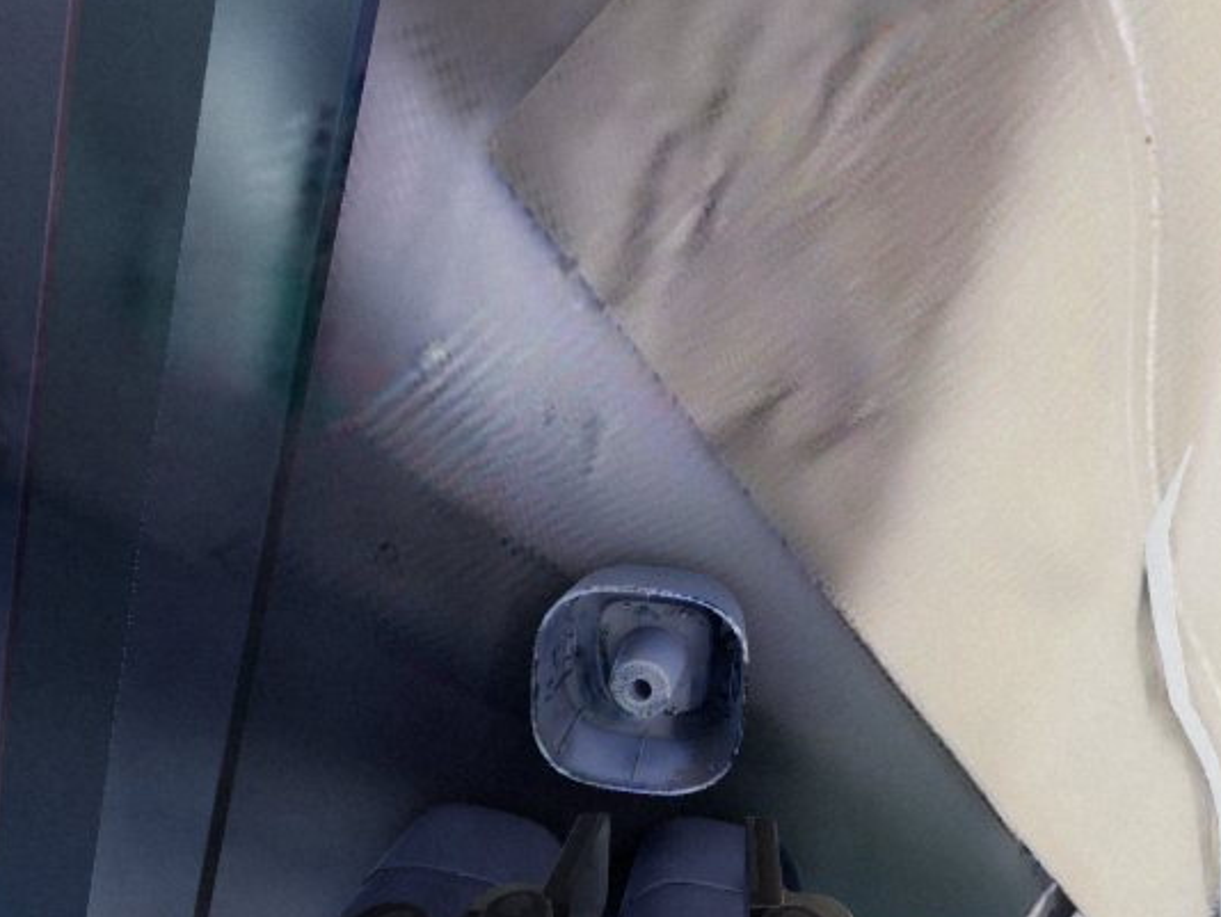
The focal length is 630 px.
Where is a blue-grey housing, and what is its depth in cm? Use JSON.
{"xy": [600, 659], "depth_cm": 27.2}
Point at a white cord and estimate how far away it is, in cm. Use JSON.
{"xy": [1176, 696], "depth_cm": 25.2}
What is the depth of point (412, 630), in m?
0.281
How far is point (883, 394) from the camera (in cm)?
24.9
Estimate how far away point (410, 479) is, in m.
0.268
